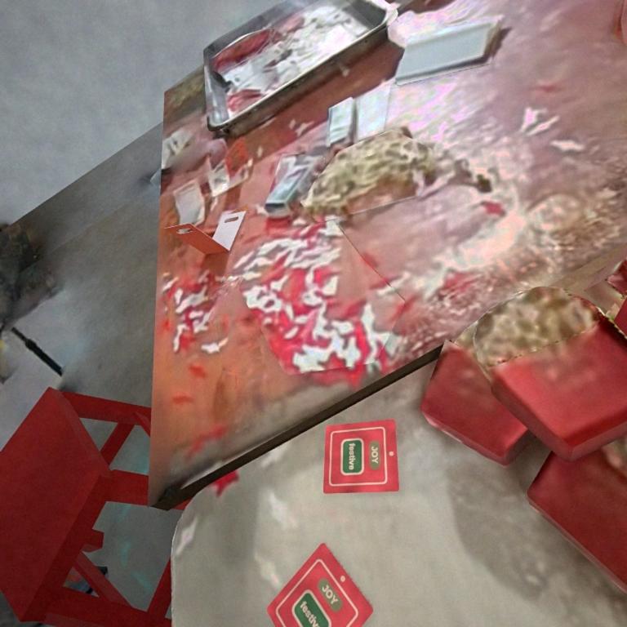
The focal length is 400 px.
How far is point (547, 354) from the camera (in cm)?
21.0
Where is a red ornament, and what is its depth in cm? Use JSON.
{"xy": [571, 411], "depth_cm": 19.4}
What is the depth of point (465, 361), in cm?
26.2
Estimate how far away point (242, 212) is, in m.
0.55
